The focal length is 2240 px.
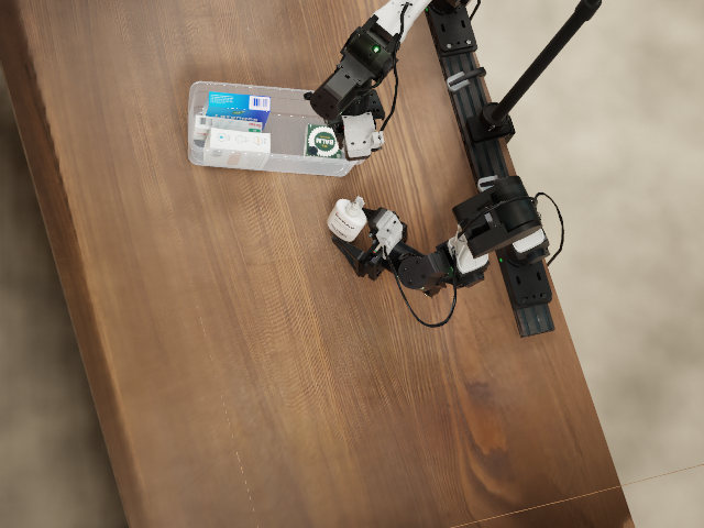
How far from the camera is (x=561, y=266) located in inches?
192.70

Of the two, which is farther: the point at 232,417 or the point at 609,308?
the point at 609,308

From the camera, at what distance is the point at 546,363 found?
4.017 metres

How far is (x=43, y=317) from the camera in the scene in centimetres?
461.9

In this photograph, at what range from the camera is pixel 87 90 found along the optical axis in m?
3.998

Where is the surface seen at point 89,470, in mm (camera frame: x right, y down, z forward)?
(-531, 418, 4540)

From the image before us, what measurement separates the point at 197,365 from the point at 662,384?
4.455 ft

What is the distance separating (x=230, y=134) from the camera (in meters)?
3.942

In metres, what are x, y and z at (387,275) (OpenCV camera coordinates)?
(0.064, 0.021, 4.006)

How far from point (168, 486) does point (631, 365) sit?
1404 mm

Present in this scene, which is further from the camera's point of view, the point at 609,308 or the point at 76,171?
the point at 609,308

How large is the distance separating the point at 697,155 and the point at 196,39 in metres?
1.451

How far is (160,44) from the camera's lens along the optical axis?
405.5 cm

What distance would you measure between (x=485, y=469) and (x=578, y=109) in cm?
132.8

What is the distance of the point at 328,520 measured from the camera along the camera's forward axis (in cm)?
384.4

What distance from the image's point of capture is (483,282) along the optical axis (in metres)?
4.041

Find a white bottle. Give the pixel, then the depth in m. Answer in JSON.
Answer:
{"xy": [340, 228], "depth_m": 3.972}

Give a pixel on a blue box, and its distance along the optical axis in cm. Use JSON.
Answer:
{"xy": [260, 110], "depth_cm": 396.5}
